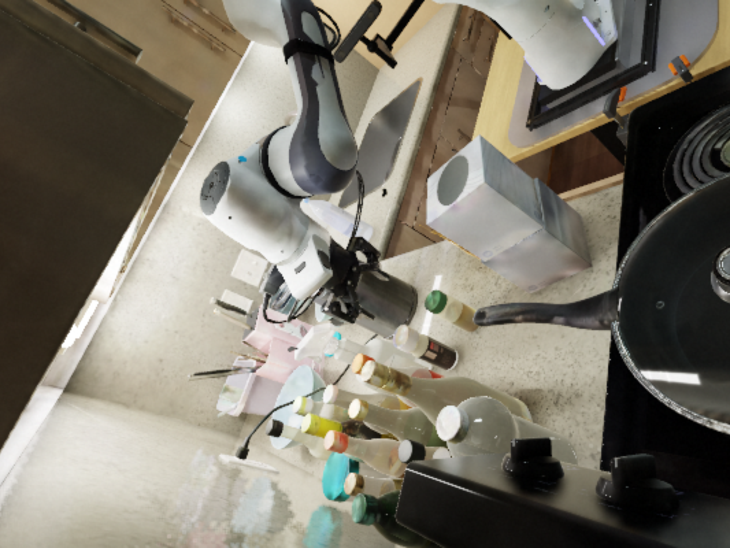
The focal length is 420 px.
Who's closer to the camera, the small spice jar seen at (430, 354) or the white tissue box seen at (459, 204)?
the white tissue box
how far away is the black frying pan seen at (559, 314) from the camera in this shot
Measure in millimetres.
roughly 513 mm
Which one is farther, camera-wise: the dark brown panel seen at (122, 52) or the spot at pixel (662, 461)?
the spot at pixel (662, 461)
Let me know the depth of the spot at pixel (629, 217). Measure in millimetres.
roughly 572 mm
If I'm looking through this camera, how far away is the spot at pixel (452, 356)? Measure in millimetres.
roughly 811 mm
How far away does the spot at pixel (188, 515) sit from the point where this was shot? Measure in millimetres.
roughly 430 mm
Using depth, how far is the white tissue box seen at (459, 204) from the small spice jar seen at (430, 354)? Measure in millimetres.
roughly 319 mm
